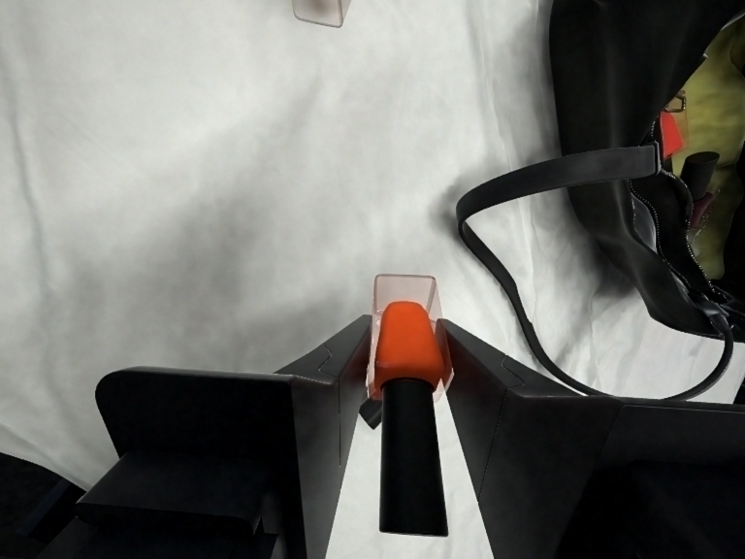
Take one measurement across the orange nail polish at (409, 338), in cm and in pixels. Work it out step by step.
Actual size ≈ 2.6 cm
Edges: (369, 336), (447, 340)
Apparent size = √((447 − 369)² + (340 − 336)²) = 78 px
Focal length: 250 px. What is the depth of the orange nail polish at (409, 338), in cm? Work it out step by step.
Depth = focal length × actual size / apparent size = 250 × 2.6 / 78 = 8.3 cm
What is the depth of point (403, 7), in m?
0.155
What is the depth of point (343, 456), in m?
0.068
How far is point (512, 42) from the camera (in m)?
0.192
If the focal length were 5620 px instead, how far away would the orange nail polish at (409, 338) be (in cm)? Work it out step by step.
Depth = focal length × actual size / apparent size = 5620 × 2.6 / 78 = 187.3 cm
